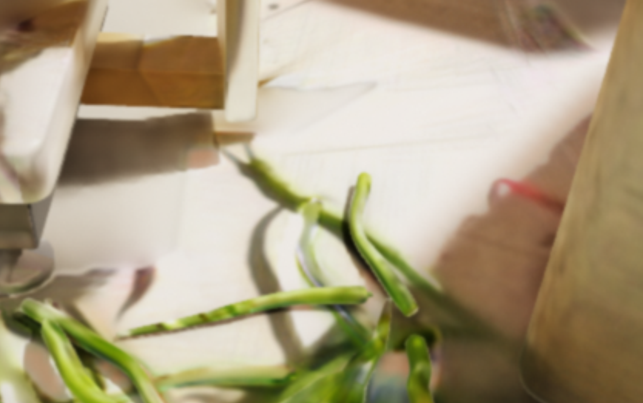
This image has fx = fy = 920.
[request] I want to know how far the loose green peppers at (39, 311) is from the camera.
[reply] 48.6 centimeters
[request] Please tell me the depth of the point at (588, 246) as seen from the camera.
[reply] 39.4 centimeters
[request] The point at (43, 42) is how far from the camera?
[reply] 47.6 centimeters
